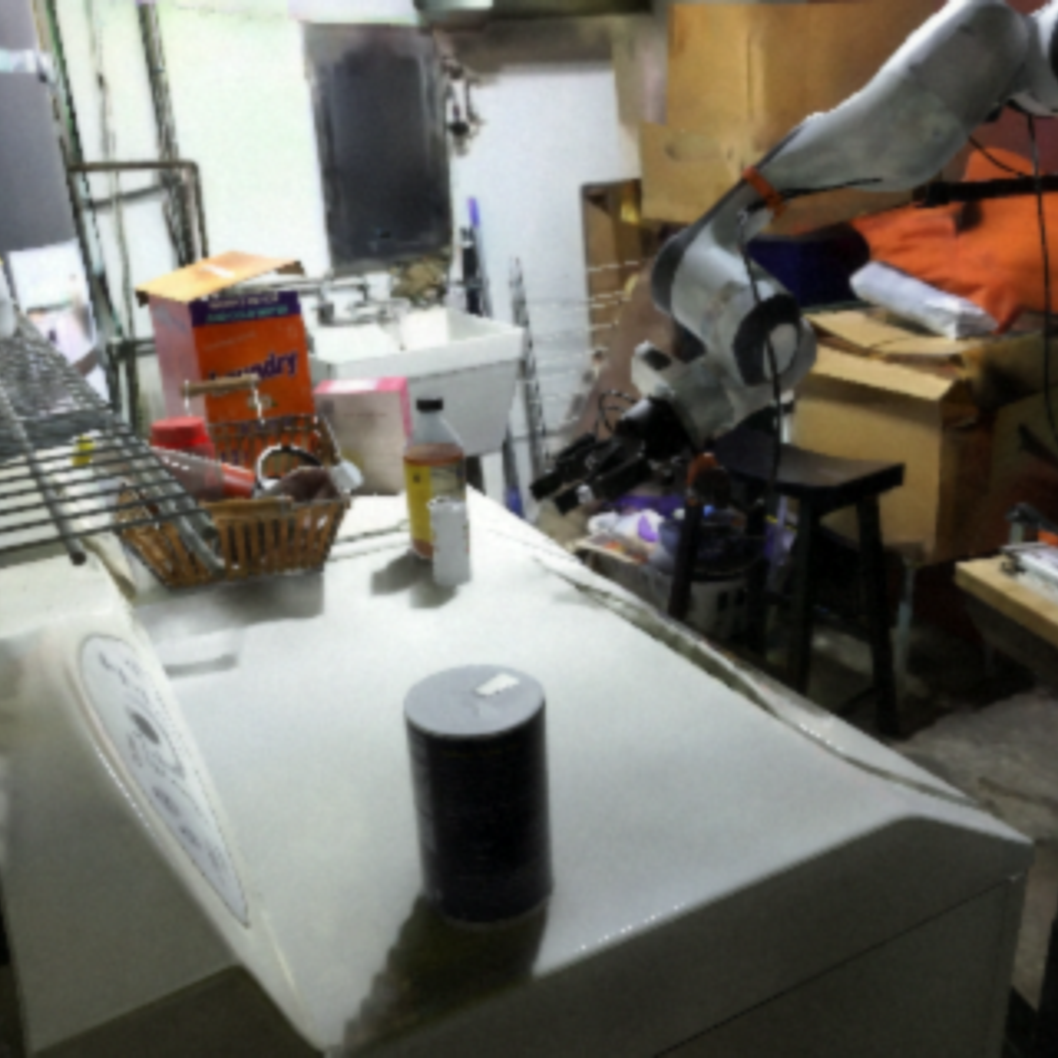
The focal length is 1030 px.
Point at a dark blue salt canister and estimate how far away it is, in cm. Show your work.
Pixel: (497, 811)
Opposite edges: (471, 664), (488, 932)
Size in pixels = sqrt((488 - 471)^2 + (932 - 664)^2) = 269 px
Real size ≈ 16.0 cm
Depth = focal length * real size / size in pixels = 1030 * 16.0 / 269 = 61.3 cm
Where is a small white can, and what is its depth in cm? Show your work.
Pixel: (441, 524)
Opposite edges: (446, 496), (455, 584)
Size in pixels = sqrt((455 - 446)^2 + (584 - 496)^2) = 88 px
Real size ≈ 9.6 cm
Depth = focal length * real size / size in pixels = 1030 * 9.6 / 88 = 112.4 cm
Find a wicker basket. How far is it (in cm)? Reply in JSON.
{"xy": [150, 560], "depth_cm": 112.4}
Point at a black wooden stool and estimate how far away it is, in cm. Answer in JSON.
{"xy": [828, 494], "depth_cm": 204.8}
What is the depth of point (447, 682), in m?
0.633
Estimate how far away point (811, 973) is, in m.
0.695
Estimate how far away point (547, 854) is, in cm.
63.2
